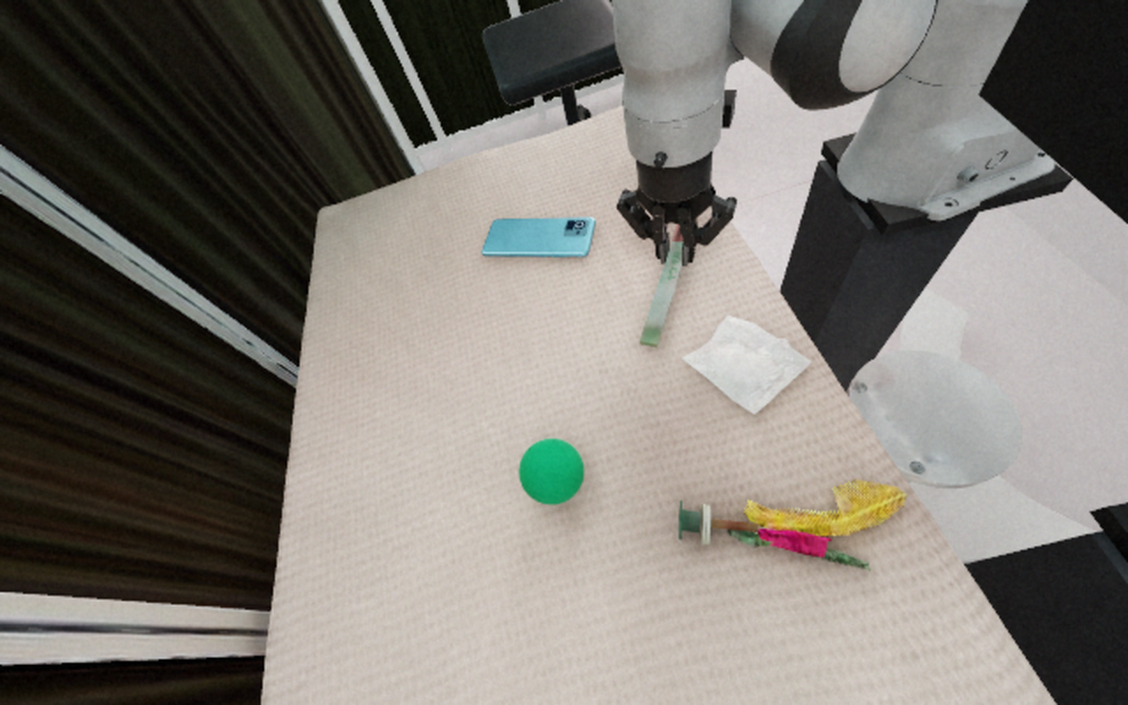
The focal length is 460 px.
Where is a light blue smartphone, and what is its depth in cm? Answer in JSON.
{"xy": [556, 237], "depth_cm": 65.8}
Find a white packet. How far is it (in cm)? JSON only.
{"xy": [753, 351], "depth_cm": 49.9}
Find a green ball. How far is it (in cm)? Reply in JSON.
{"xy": [557, 469], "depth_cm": 42.4}
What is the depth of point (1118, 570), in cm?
35.6
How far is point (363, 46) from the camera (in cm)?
172.3
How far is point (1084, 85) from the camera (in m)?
0.036
